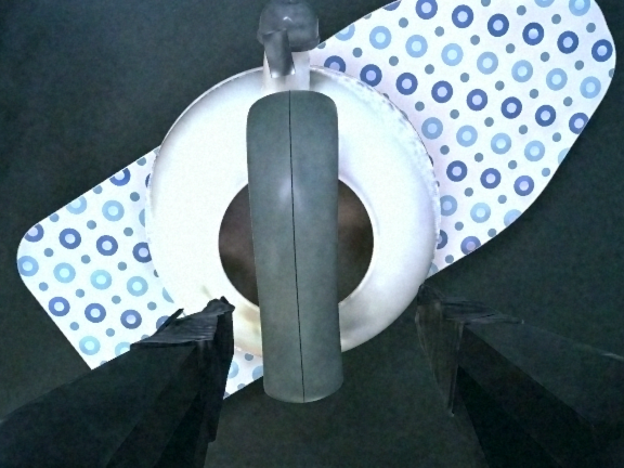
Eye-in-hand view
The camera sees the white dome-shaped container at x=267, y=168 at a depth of 16.1 centimetres.
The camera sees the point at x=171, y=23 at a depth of 29.5 centimetres.
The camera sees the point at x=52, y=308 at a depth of 28.7 centimetres.
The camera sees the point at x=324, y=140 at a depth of 16.4 centimetres.
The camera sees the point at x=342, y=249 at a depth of 28.4 centimetres.
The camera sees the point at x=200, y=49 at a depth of 29.8 centimetres.
